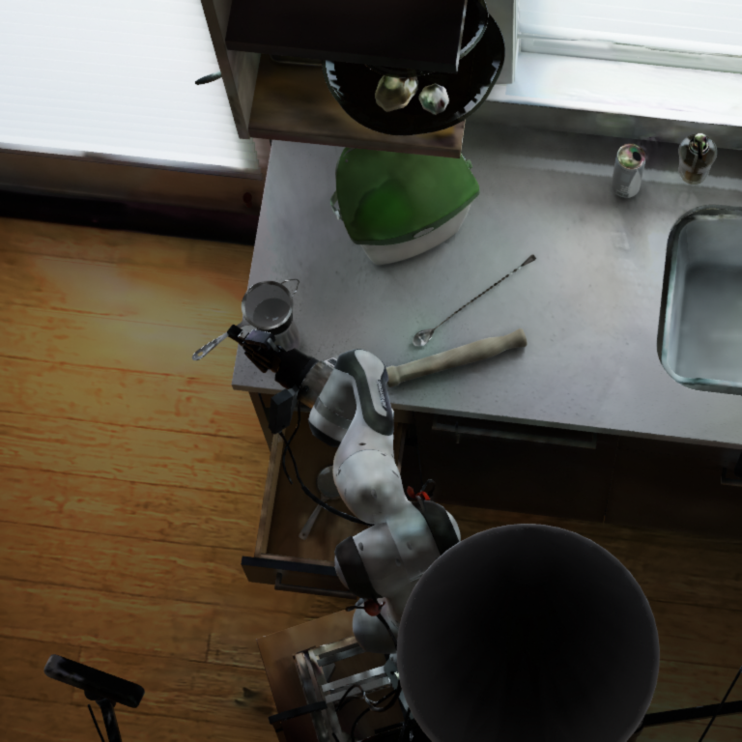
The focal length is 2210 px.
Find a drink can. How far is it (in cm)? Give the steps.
Position in the image: (623, 164)
Opposite edges: (614, 168), (642, 173)
Apparent size = sqrt((642 - 614)^2 + (173 - 168)^2) = 28 px
Physical size: about 5.9 cm
Distance = focal length * physical size / apparent size = 2210 * 5.9 / 28 = 465.7 cm
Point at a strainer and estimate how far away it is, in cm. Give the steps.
Position in the image: (267, 299)
Opposite edges: (241, 302), (293, 305)
Apparent size = sqrt((293 - 241)^2 + (305 - 302)^2) = 52 px
Physical size: about 10.0 cm
Distance = focal length * physical size / apparent size = 2210 * 10.0 / 52 = 425.0 cm
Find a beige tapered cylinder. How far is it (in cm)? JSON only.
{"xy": [423, 369], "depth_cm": 436.6}
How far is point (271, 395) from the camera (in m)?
4.515
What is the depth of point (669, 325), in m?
4.438
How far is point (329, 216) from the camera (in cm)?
451.7
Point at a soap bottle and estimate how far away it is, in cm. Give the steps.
Position in the image: (696, 155)
Opposite edges: (679, 158), (715, 158)
Apparent size = 715 - 679 = 36 px
Physical size: about 7.2 cm
Distance = focal length * physical size / apparent size = 2210 * 7.2 / 36 = 442.0 cm
